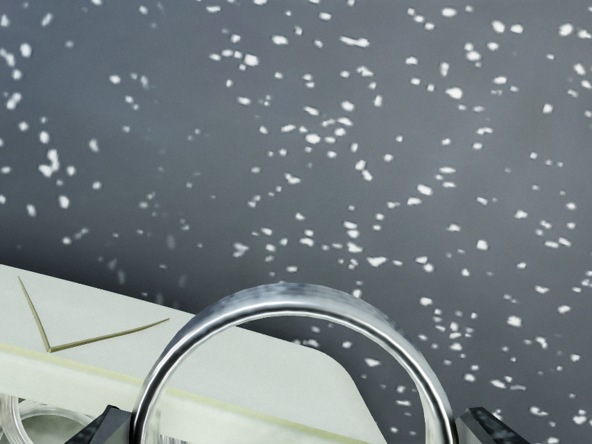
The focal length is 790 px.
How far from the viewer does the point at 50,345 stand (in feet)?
0.773

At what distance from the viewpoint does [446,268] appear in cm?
34.5

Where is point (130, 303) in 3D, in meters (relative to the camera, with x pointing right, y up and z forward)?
(-0.066, -0.032, 0.312)

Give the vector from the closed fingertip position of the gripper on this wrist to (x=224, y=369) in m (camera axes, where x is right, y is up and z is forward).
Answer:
(-0.023, -0.017, 0.125)

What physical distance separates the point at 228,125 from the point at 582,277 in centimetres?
16.7

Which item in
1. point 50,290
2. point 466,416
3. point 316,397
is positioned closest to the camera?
point 466,416

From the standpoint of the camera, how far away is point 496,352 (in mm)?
352

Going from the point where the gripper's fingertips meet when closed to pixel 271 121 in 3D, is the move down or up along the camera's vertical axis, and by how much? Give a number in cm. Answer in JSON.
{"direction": "up", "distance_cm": 7.4}

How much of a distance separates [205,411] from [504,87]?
8.03 inches

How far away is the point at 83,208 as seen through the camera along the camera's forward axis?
1.094ft

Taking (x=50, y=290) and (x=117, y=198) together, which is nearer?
(x=50, y=290)

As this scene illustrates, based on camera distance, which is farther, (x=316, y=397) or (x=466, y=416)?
(x=316, y=397)

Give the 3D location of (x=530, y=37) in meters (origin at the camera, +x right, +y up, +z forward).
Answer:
(0.097, 0.076, 0.330)

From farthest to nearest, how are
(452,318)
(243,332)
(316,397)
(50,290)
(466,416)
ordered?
(452,318) > (243,332) > (50,290) > (316,397) > (466,416)

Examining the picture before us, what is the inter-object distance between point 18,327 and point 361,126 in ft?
0.530

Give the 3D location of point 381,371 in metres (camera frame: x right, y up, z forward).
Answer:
(0.038, -0.066, 0.351)

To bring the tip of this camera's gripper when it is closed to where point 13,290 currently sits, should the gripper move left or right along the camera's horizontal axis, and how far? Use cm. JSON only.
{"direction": "left", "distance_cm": 10.1}

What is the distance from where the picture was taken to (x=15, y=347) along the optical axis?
0.195 metres

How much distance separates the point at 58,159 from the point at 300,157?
10.1 cm

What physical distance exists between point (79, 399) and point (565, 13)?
25.0cm

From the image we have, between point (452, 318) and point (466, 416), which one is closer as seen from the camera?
point (466, 416)

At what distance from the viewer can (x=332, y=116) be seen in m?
0.331

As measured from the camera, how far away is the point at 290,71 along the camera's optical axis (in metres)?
0.328

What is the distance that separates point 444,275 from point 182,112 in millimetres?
132

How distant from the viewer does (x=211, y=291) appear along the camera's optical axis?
342mm

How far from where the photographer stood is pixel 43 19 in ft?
1.050

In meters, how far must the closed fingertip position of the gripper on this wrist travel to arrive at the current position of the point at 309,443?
0.061
